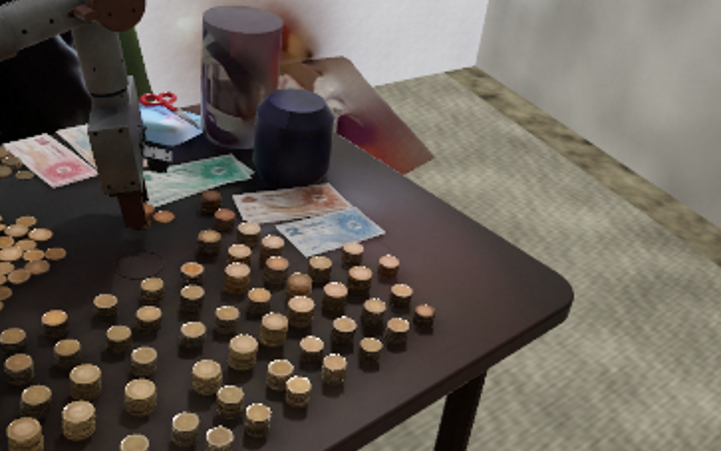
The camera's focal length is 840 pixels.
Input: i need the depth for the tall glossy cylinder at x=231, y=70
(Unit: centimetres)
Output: 122.3 cm.
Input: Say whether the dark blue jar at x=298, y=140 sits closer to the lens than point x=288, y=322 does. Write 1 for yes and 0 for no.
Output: 0
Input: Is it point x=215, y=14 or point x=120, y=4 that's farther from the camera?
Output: Point x=215, y=14.
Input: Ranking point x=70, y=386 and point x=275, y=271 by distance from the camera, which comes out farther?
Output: Point x=275, y=271.
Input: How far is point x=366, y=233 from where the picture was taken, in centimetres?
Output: 114.1 cm.
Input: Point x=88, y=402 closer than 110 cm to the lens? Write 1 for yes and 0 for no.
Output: 1
